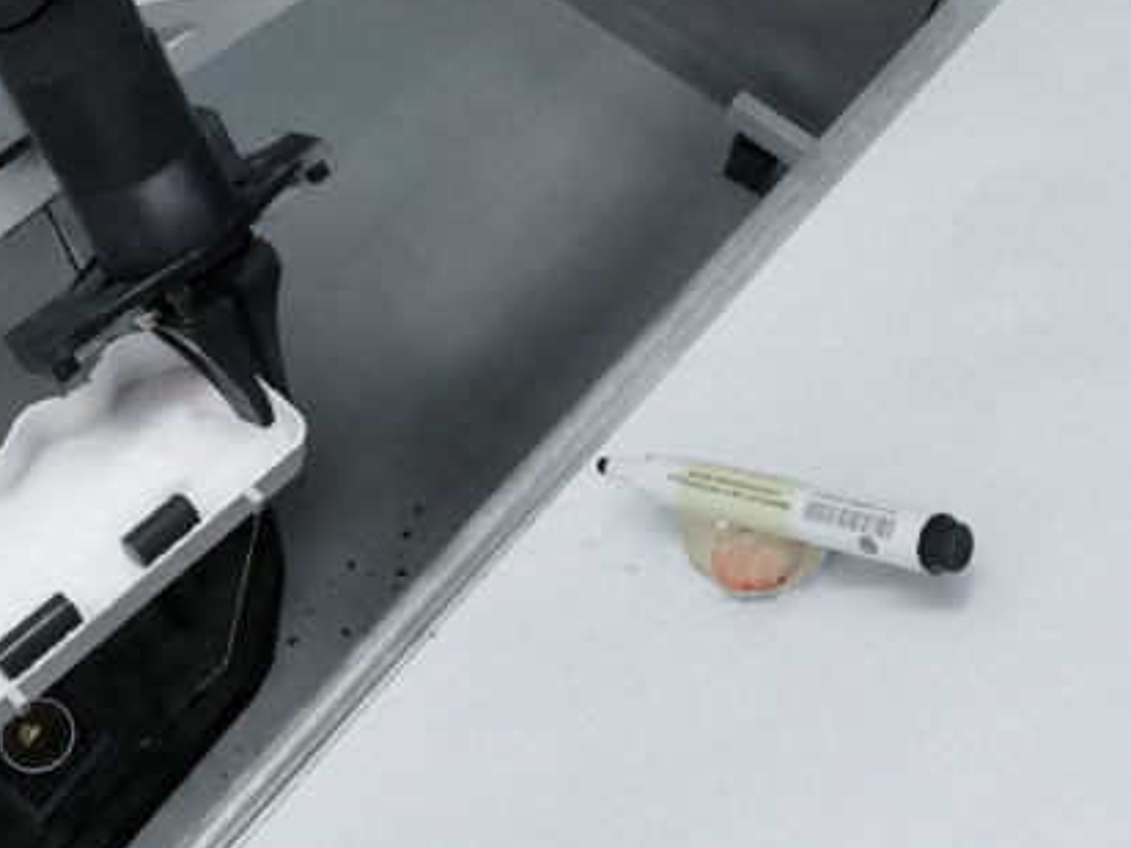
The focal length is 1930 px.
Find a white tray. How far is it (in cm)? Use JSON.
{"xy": [91, 489], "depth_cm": 78.2}
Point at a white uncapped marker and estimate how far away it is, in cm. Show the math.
Location: (742, 509)
Endpoints: (768, 595), (790, 477)
Span in the image = √((790 − 768)² + (595 − 477)²) = 120 px
True span ≈ 3.5 cm
Distance = focal length × true span / span in the image = 1930 × 3.5 / 120 = 56.3 cm
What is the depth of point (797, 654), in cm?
52.7
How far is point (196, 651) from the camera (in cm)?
141.4
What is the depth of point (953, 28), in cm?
75.8
